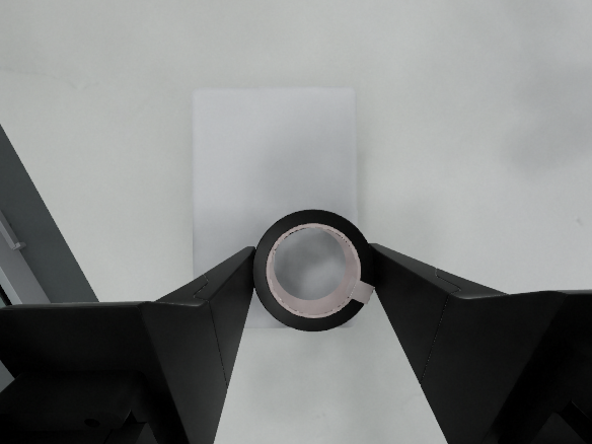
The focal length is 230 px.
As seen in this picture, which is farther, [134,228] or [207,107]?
[134,228]

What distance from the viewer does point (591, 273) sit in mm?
200

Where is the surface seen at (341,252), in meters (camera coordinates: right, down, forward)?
(0.027, 0.019, 0.140)

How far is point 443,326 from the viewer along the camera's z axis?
63 millimetres

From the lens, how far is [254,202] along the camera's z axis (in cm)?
14.0

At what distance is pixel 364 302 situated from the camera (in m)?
0.10

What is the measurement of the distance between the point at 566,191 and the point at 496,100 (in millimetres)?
98

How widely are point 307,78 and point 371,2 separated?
0.08 meters

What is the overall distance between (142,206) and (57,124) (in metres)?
0.10

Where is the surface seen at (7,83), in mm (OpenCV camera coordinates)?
(-251, -120, 192)

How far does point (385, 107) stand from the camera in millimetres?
199

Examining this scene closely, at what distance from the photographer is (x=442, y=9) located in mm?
203

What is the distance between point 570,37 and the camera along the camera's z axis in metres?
0.20

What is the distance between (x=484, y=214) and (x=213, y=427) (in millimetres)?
239

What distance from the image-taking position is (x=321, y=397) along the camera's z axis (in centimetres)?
19.2

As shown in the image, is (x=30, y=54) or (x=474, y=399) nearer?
(x=474, y=399)

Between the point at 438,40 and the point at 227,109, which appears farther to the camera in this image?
the point at 438,40
